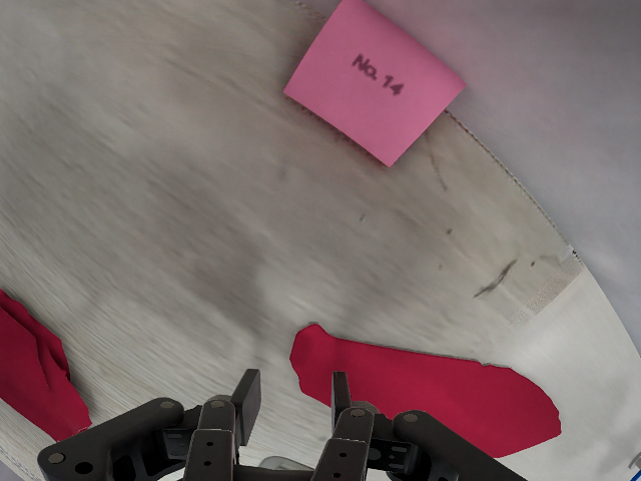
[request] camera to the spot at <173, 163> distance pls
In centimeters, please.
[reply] 14.1 centimeters
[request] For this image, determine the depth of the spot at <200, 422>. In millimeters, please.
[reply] 92 millimeters
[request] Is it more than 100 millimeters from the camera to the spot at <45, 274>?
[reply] yes
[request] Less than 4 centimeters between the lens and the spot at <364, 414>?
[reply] no
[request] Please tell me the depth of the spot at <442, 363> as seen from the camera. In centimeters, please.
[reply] 16.9 centimeters
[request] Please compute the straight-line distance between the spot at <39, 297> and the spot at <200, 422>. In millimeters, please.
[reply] 152 millimeters
